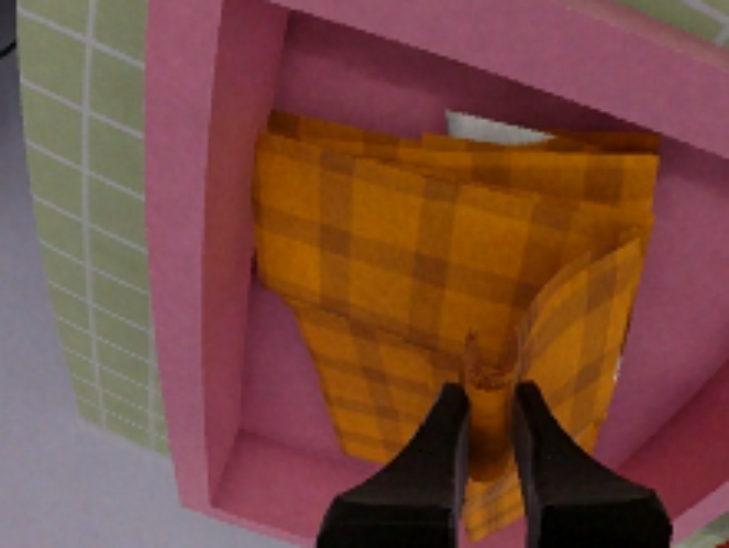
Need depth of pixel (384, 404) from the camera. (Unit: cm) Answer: 34.1 cm.
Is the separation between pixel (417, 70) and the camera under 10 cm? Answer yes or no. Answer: No.
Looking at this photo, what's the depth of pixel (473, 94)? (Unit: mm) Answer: 214 mm.
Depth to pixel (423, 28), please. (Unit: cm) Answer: 13.7 cm.
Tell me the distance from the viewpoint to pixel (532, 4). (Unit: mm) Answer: 126 mm.
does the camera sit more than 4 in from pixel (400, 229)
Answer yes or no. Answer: Yes.
